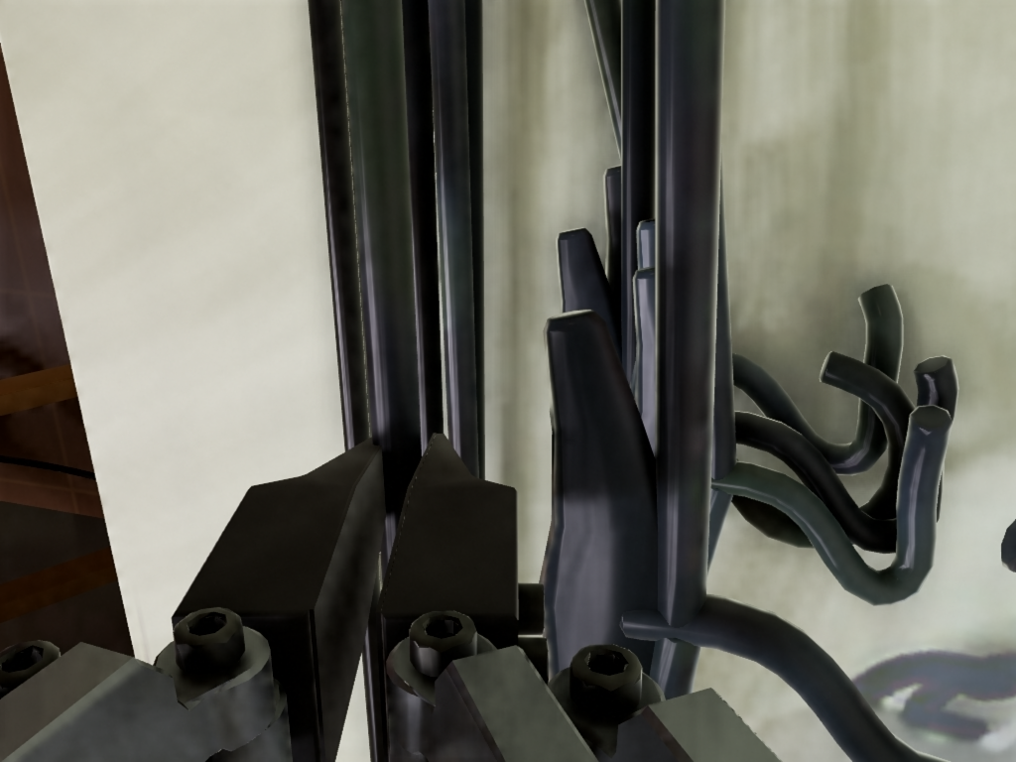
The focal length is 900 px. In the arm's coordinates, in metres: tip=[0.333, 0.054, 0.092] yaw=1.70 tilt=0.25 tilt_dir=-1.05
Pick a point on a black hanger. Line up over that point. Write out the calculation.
Black hanger: at (340, 164)
Where the gripper would land: (527, 281)
Error right in the image ≈ -0.043 m
Error up in the image ≈ 0.028 m
Image right, in the arm's axes = (cos(yaw), sin(yaw)) = (cos(1.70), sin(1.70)) = (-0.129, 0.992)
Image up, in the arm's axes = (-sin(yaw), cos(yaw)) = (-0.992, -0.129)
Move = error right · image right + error up · image up = -0.043 · (-0.129, 0.992) + 0.028 · (-0.992, -0.129) = (-0.022, -0.046) m
New position = tip + move = (0.333, 0.054) + (-0.022, -0.046) = (0.311, 0.008) m
Length of the move = √((-0.022)² + (-0.046)²) = 0.051 m
Lined up to begin with (within 0.02 m)? 0.051 ≥ 0.02, so no
